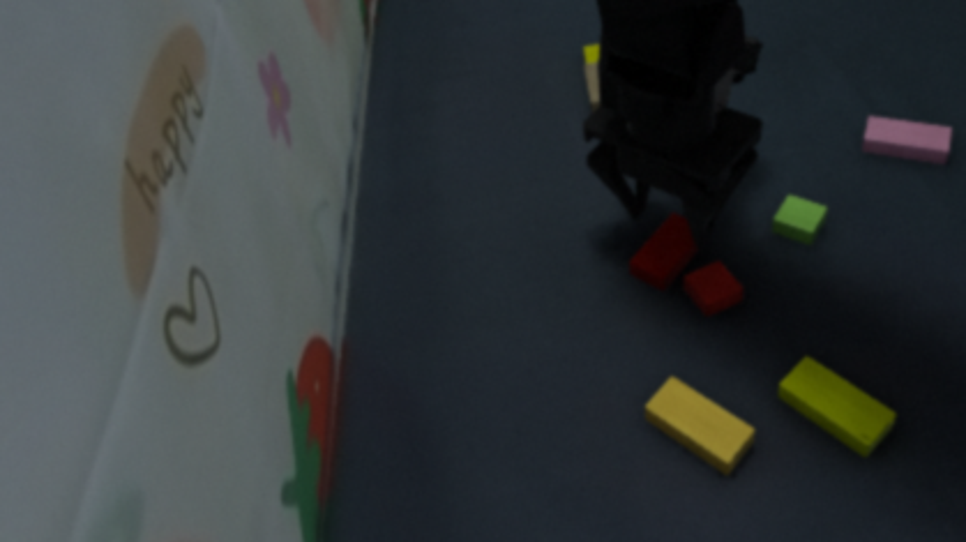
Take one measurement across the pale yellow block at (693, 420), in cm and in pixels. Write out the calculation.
True span ≈ 6.2 cm
Edge pixels: (655, 395), (743, 454)
Span in pixels = √((743 − 655)² + (454 − 395)²) = 106 px
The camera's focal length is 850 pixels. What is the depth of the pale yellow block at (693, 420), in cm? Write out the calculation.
Depth = focal length × true span ÷ span in pixels = 850 × 6.2 ÷ 106 = 49.7 cm
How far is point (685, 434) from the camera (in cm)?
52.5
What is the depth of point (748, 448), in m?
0.53
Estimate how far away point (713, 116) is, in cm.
54.7
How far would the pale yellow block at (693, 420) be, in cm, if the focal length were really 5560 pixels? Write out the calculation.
Depth = focal length × true span ÷ span in pixels = 5560 × 6.2 ÷ 106 = 325.2 cm
